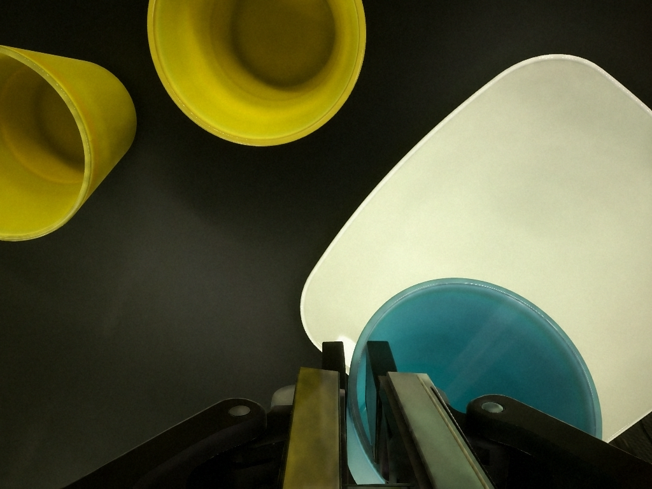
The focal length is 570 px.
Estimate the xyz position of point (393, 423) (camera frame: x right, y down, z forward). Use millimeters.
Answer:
(14, 36, 115)

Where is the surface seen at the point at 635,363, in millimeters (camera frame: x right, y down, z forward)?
(179, 69, 327)

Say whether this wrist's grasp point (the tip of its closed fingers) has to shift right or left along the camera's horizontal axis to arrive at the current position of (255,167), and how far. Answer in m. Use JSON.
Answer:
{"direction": "left", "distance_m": 0.047}

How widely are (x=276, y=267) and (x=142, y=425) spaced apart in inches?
5.78

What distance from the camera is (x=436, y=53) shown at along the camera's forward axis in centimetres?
27.8

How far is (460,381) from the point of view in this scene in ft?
0.766

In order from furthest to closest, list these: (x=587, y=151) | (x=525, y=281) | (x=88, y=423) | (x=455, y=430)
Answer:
(x=88, y=423) > (x=525, y=281) > (x=587, y=151) > (x=455, y=430)

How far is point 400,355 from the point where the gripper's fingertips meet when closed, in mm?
47

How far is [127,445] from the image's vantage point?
0.378 metres

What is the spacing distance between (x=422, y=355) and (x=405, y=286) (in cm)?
9.3

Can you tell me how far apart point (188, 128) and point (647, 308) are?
27.0cm

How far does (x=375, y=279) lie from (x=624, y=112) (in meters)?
0.149

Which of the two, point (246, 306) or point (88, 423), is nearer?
point (246, 306)

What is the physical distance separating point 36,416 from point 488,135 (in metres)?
0.330

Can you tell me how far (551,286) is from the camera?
0.318 m

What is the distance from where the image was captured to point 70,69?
235mm

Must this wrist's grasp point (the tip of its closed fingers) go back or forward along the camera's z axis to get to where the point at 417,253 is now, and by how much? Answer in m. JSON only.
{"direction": "forward", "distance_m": 0.129}

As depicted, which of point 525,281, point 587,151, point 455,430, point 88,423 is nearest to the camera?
point 455,430

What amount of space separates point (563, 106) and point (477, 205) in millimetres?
63

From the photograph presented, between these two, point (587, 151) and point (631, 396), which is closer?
point (587, 151)

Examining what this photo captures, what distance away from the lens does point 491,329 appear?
0.204 metres

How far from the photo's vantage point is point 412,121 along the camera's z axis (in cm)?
29.0

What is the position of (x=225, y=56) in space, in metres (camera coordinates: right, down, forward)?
(-0.047, -0.088, 0.265)

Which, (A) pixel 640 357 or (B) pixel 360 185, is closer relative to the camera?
(B) pixel 360 185

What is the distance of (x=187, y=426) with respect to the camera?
0.124 metres

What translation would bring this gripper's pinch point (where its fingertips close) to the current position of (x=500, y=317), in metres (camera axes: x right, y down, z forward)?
(0.051, -0.015, 0.015)

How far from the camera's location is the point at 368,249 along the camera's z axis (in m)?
0.307
